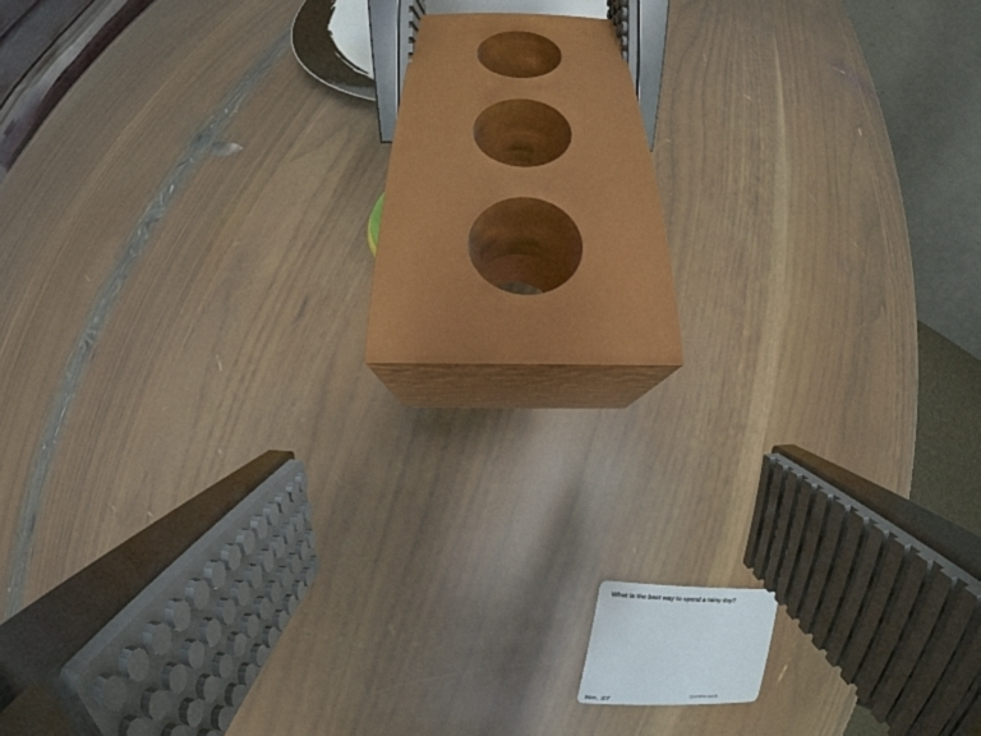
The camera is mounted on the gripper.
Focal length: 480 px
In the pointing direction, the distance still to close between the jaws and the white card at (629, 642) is 0.070 meters.
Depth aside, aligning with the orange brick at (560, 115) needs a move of 0.006 meters right and 0.075 meters up.
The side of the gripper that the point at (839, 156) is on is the right.
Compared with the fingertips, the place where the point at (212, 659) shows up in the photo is lower.
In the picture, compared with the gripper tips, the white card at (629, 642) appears lower.
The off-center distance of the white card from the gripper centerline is 0.048 meters right.
